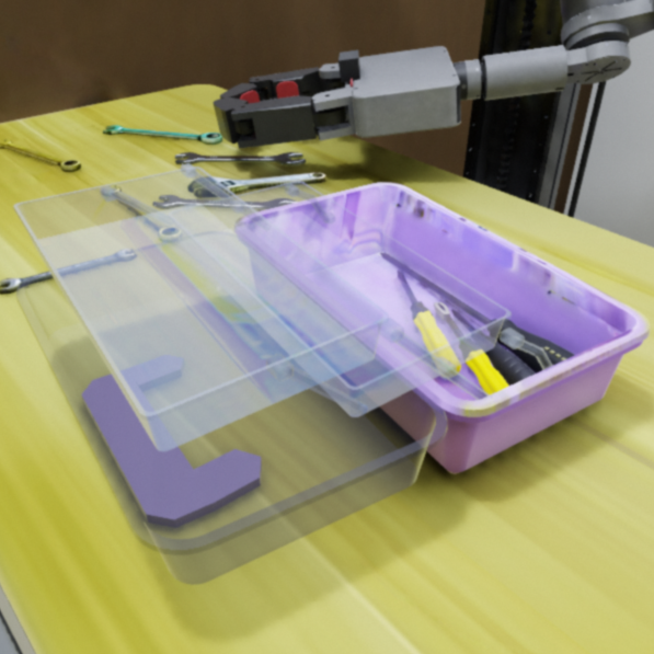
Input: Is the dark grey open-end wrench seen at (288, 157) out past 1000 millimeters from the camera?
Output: No
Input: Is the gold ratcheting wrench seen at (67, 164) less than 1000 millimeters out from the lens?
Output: Yes
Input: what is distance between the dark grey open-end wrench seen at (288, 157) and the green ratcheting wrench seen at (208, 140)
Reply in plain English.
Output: The Euclidean distance from the dark grey open-end wrench seen at (288, 157) to the green ratcheting wrench seen at (208, 140) measures 119 millimeters.
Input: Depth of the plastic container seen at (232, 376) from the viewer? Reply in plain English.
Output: The distance between the lens and the plastic container seen at (232, 376) is 311 millimeters.
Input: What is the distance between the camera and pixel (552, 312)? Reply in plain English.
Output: The z-distance from the camera to pixel (552, 312) is 458 millimeters.
